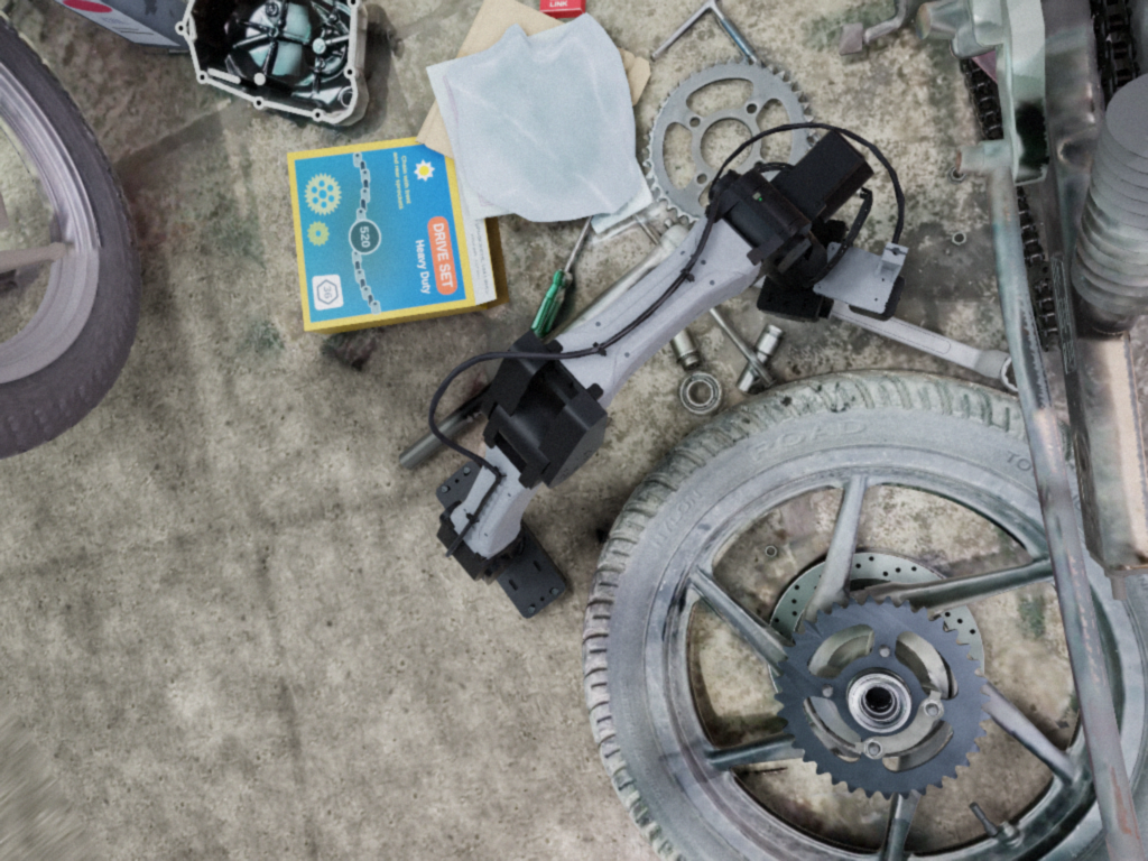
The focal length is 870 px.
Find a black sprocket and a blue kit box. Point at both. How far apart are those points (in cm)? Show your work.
Black sprocket: at (793, 683), depth: about 84.1 cm
Blue kit box: at (348, 215), depth: about 109.0 cm
Difference across the image: about 71.4 cm
Depth difference = 109.0 - 84.1 = 24.9 cm
Straight-line distance = sqrt(difference across the image^2 + depth difference^2) = sqrt(71.4^2 + 24.9^2) = 75.6 cm
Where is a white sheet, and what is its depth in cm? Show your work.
Pixel: (570, 86)
Opposite edges: (531, 40), (561, 220)
Size in pixels = sqrt((561 - 531)^2 + (220 - 40)^2) = 182 px
Actual size: about 21.4 cm
Distance from the camera = focal length * actual size / size in pixels = 870 * 21.4 / 182 = 102.3 cm
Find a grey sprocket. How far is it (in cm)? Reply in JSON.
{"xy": [775, 90], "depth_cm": 97.2}
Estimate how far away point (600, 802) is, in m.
1.07
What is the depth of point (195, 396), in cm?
122.4
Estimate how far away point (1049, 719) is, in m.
0.92
